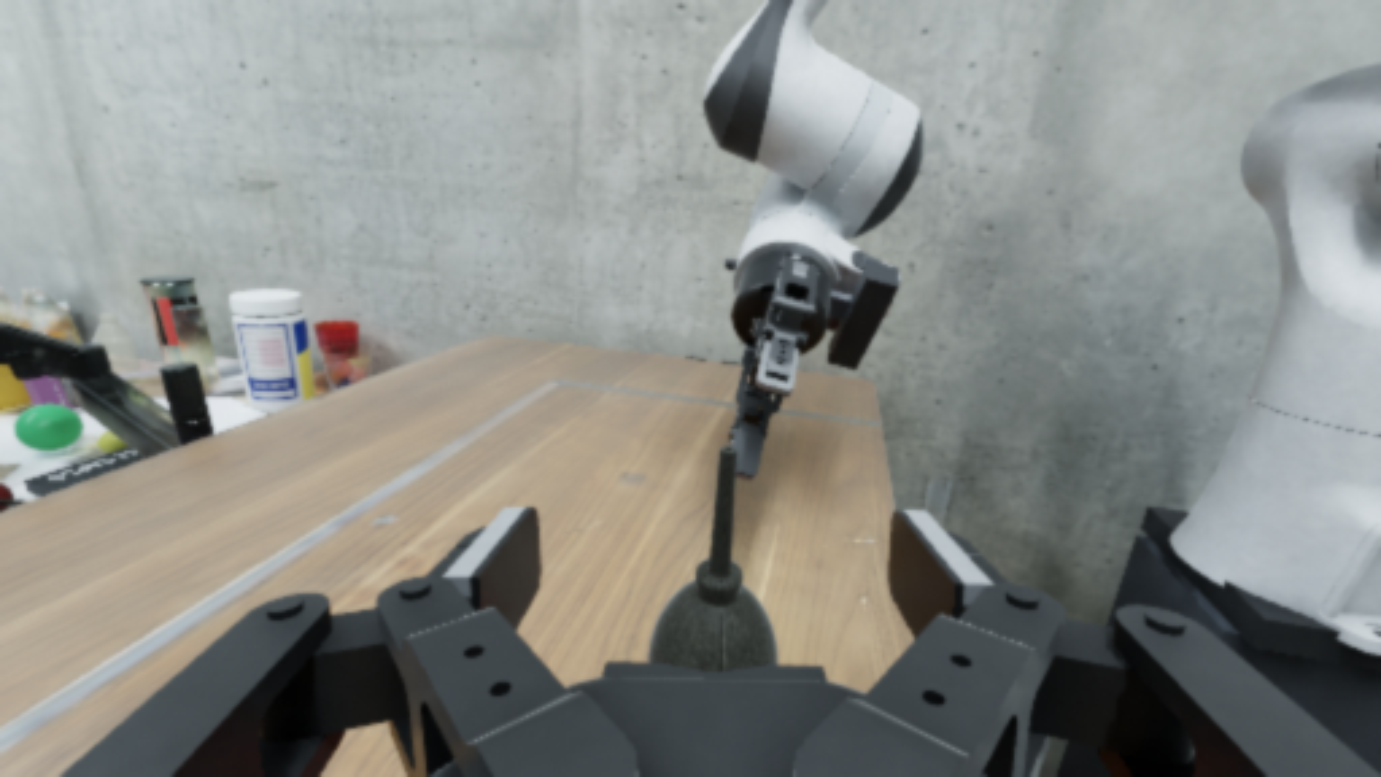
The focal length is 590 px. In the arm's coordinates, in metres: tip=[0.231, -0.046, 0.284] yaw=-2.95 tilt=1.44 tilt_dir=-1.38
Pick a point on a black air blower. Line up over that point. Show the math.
Black air blower: at (721, 616)
Where the gripper would land: below the image
Gap right in the image ≈ 0.007 m
Gap up in the image ≈ 0.054 m
Image right, in the arm's axes = (cos(yaw), sin(yaw)) = (cos(-2.95), sin(-2.95)) = (-0.982, -0.190)
Image up, in the arm's axes = (-sin(yaw), cos(yaw)) = (0.190, -0.982)
Move = gap right * image right + gap up * image up = 0.007 * (-0.982, -0.190) + 0.054 * (0.190, -0.982) = (0.003, -0.054) m
Goal = tip + move = (0.231, -0.046) + (0.003, -0.054) = (0.234, -0.100) m
Distance to move = sqrt(0.003^2 + (-0.054)^2) = 0.054 m
Lined up to begin with (within 0.02 m)? 0.054 >= 0.02, so no
